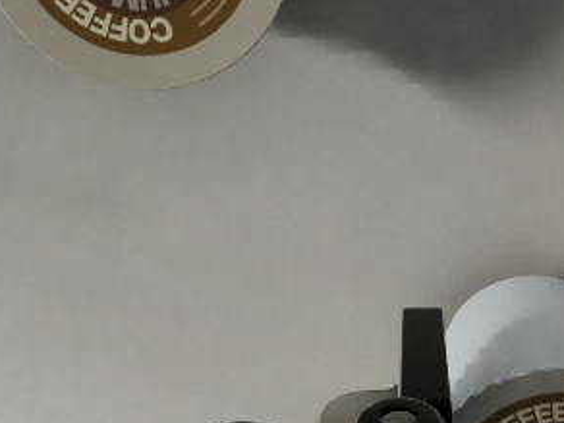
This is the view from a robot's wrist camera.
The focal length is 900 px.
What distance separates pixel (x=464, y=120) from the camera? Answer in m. 0.193
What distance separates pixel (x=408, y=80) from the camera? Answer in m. 0.192
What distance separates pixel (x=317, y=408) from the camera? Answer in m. 0.226
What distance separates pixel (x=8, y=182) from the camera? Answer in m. 0.215
